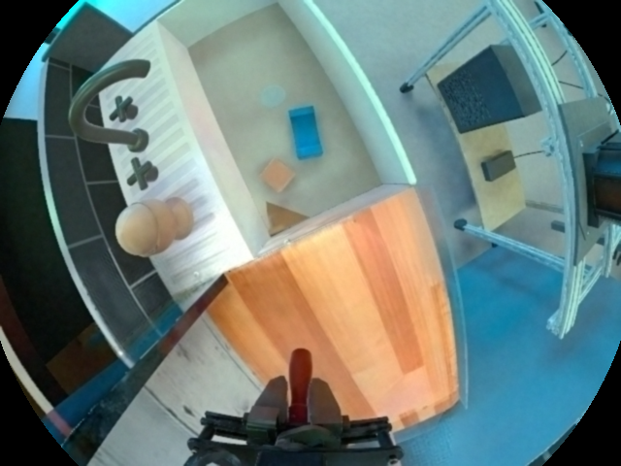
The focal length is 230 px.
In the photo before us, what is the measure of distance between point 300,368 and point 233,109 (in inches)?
11.96

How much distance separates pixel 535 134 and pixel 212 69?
1306 mm

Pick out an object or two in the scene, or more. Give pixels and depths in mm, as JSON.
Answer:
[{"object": "pale wooden container", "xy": [179, 219], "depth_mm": 188}, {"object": "blue curved block", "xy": [304, 121], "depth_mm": 249}, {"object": "light brown block", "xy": [275, 177], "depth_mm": 250}]

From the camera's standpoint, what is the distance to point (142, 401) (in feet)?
0.307

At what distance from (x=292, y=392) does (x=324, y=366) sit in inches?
4.88

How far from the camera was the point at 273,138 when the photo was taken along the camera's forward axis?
0.883ft

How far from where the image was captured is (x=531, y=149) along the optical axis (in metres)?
0.648

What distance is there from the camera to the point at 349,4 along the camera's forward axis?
1.817 ft

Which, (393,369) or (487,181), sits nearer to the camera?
(393,369)

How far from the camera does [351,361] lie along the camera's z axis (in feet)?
0.761

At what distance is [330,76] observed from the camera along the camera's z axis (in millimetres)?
240

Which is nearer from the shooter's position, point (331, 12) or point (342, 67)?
point (342, 67)

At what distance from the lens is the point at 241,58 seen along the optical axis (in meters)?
0.243

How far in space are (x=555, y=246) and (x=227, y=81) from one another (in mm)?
1617

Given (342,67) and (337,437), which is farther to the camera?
(342,67)

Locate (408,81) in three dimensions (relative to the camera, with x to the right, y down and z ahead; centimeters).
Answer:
(30.4, -47.3, 54.9)

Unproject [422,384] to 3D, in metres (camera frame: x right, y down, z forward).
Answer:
(0.160, 0.216, 0.244)

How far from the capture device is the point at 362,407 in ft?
0.832
